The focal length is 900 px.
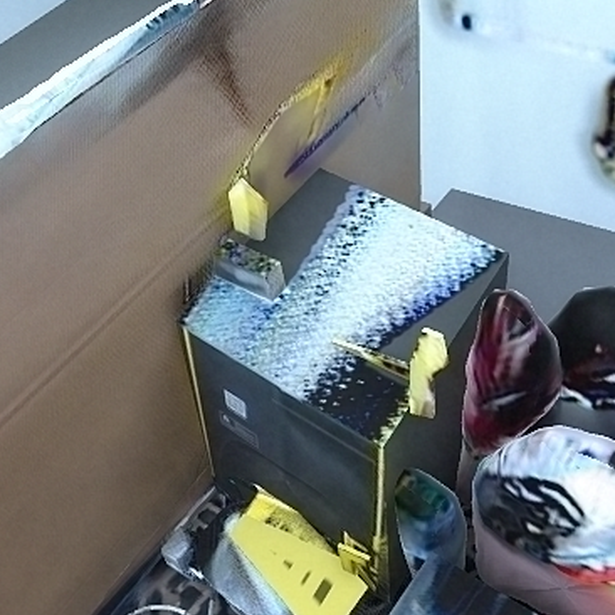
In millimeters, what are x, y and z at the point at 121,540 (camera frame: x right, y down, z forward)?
(-163, 204, 770)

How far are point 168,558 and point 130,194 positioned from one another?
36.9cm

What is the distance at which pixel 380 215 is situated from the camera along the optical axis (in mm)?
794

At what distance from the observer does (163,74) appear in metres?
0.62

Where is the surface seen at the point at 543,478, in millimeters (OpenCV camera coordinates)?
(161, 117, 624)

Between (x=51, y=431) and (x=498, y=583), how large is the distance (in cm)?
38.0

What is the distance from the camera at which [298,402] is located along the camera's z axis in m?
0.67

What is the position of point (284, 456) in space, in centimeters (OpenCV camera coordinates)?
(-1.9, 12.3, 73.8)

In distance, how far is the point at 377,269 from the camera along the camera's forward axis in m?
0.75

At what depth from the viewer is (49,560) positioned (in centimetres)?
68.3

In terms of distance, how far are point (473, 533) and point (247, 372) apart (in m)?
0.29

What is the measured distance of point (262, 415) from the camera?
719 mm

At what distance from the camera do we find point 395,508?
2.246 feet

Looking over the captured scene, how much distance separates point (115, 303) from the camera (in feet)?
2.14

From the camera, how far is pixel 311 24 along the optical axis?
755 mm

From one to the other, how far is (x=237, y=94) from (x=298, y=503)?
0.35m
